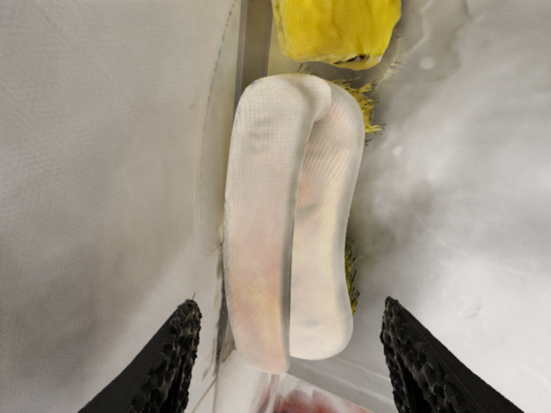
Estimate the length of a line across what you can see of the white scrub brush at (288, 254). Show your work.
Physical size ≈ 11.9 cm
Opposite edges: (270, 373), (318, 69)
Size in the image = √((318 − 270)² + (373 − 69)²) = 308 px
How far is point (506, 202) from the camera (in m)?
0.132
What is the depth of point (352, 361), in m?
0.193
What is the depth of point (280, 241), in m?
0.095
